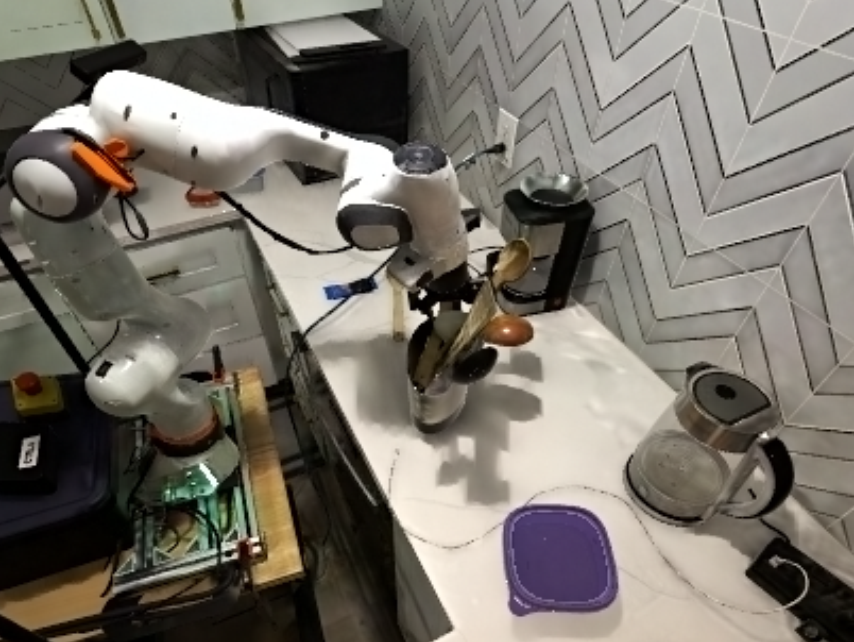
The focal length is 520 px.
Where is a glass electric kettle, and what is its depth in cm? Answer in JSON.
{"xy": [689, 477], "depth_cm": 78.9}
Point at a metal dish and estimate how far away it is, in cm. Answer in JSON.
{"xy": [536, 183], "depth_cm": 110.4}
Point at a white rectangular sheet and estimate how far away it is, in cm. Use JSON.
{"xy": [338, 32], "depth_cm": 153.8}
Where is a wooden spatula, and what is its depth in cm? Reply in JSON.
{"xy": [470, 328], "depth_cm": 83.7}
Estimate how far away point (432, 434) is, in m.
1.006
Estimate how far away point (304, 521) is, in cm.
188.5
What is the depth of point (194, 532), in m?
1.082
